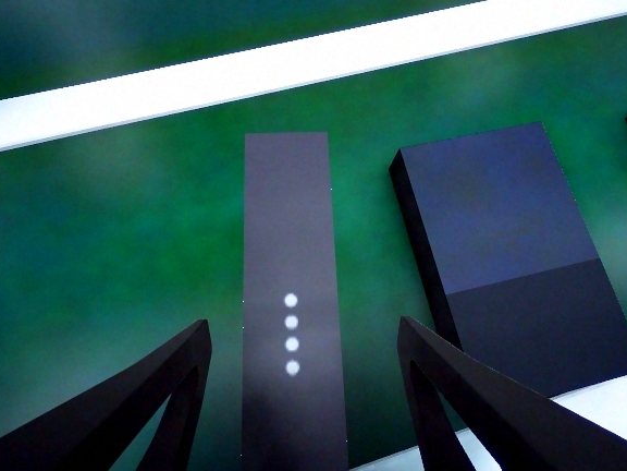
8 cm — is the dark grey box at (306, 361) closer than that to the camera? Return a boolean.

false

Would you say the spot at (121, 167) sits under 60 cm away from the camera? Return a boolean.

true

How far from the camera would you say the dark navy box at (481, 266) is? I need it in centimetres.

21.0

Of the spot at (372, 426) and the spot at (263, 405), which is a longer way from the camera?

spot at (372, 426)

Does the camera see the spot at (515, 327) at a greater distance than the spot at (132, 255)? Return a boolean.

false

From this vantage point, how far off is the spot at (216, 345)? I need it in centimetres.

22.8

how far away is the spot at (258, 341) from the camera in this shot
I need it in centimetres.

12.1

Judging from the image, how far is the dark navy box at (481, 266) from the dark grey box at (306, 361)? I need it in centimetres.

14.4

